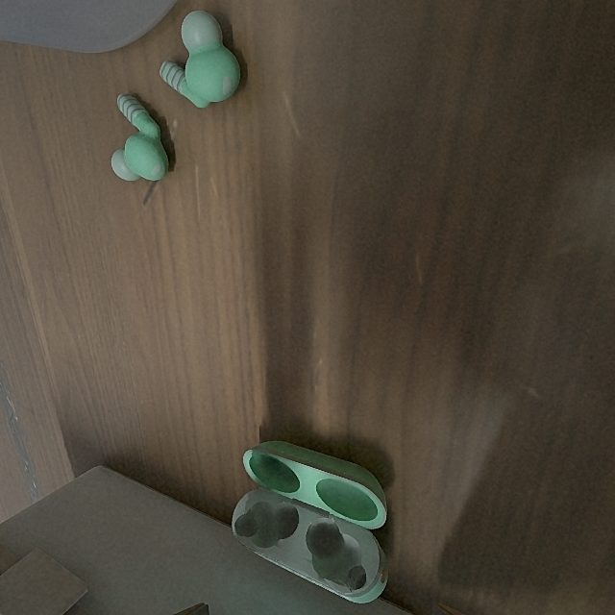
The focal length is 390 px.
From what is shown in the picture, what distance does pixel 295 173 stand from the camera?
0.124 metres

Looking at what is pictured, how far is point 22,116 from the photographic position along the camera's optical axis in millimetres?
183

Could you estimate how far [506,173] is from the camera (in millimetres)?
96

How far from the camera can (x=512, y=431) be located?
0.377ft

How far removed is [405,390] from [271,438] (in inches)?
2.66

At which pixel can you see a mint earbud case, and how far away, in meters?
(299,525), 0.145 meters

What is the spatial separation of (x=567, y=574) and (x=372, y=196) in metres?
0.130

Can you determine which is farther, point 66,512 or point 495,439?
point 66,512

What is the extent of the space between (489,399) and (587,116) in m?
0.075

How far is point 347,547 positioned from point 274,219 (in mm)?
119

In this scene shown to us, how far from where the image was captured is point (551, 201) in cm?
9.3

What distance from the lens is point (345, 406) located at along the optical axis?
5.60 inches

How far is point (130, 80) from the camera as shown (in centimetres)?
14.5

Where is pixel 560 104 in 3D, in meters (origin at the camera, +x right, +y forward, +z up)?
(0.056, 0.087, 0.045)

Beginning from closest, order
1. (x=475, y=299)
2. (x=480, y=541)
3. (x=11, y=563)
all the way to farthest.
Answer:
(x=475, y=299) → (x=480, y=541) → (x=11, y=563)

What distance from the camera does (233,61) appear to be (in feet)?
0.375

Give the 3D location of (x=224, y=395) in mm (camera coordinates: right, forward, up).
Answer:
(-37, 173, -39)

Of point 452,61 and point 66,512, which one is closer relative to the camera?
point 452,61
